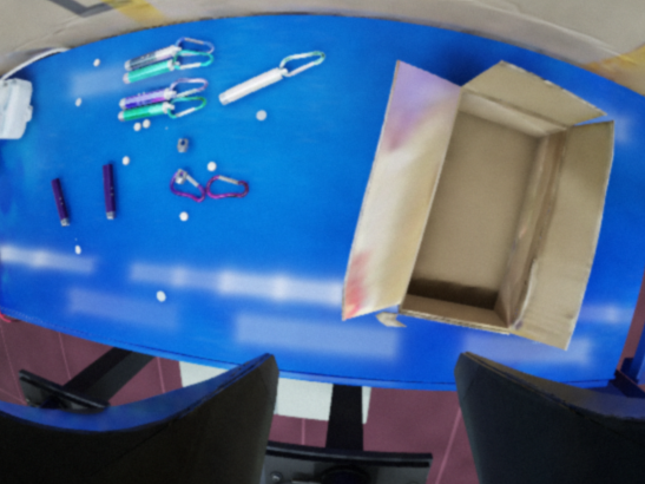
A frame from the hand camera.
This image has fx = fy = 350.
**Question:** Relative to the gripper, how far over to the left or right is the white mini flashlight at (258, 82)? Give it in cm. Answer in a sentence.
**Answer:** It comes to 9.8 cm to the left.

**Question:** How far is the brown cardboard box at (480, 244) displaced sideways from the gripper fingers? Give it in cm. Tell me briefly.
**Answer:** Around 11.9 cm to the right.

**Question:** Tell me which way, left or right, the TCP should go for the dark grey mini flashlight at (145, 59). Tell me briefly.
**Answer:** Left, I think.

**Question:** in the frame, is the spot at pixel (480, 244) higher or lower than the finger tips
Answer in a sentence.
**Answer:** The spot at pixel (480, 244) is higher in the frame.

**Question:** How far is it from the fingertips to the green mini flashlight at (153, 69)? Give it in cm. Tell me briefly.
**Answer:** 36.7 cm in a straight line.

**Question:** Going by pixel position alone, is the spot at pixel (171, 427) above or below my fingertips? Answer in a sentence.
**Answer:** In the picture, the spot at pixel (171, 427) is below the fingertips.

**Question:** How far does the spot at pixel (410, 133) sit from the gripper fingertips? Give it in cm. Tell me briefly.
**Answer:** 18.0 cm away.

